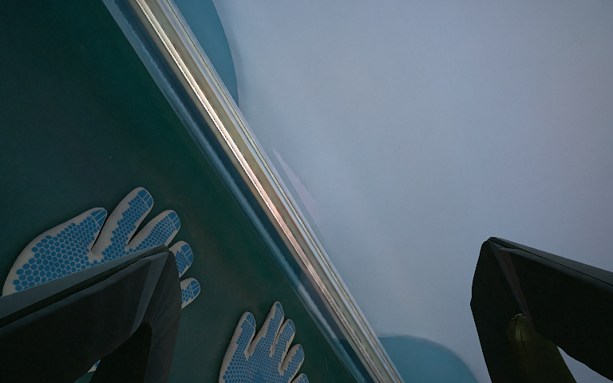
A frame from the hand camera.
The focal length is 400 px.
How far does the arm still need to advance before the fingertips are even with pixel 577,59? -> 350 mm
Before approaching pixel 577,59, how far must I move horizontally and vertically to be lined up? -> 264 mm to the right, 6 mm up
For the fingers to point straight at pixel 53,9, how much horizontal and vertical travel is needed? -> 249 mm to the left, 50 mm up
Give the horizontal offset in the image from the fingertips to pixel 464,88. -> 164 mm to the right
How far is pixel 53,9 in front of your fingers, counting only the direction they point? -> 362 mm
Along the approach axis only, how far from the fingertips to pixel 464,88? -> 370 mm
